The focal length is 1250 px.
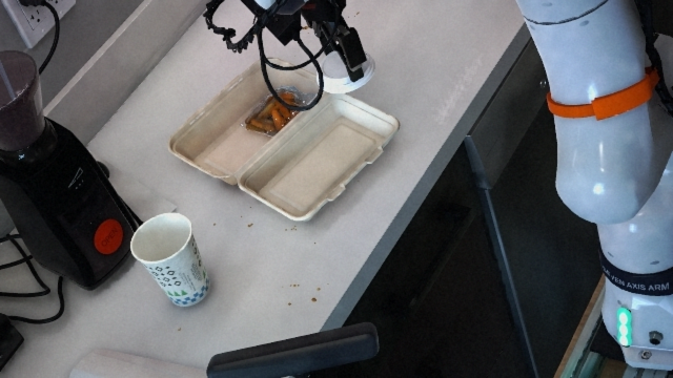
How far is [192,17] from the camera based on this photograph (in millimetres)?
2222

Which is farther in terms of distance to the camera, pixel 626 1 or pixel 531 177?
pixel 531 177

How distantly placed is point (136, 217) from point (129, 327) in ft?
0.69

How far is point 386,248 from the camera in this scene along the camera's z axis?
1.76 metres

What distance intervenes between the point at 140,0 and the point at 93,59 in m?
0.15

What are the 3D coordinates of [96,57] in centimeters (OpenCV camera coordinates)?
(-39.3, -21.6, 205.1)

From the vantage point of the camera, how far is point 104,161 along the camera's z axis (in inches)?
79.55

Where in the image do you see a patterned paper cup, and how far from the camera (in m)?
(156,249), 1.746 m

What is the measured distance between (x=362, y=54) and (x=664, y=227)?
55.0 cm

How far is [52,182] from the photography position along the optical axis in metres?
1.71

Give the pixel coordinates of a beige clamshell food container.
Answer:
[309,162]

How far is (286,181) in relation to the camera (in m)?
1.86

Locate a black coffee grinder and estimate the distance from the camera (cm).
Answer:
(47,185), 170.9 cm

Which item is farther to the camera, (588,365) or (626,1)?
(588,365)

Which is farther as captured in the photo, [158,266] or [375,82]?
[375,82]

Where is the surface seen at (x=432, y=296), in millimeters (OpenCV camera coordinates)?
(149, 167, 1940)

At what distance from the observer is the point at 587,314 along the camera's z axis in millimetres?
1703

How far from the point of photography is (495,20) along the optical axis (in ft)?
6.58

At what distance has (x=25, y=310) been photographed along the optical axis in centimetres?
183.3

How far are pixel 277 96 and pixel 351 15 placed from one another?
462 millimetres
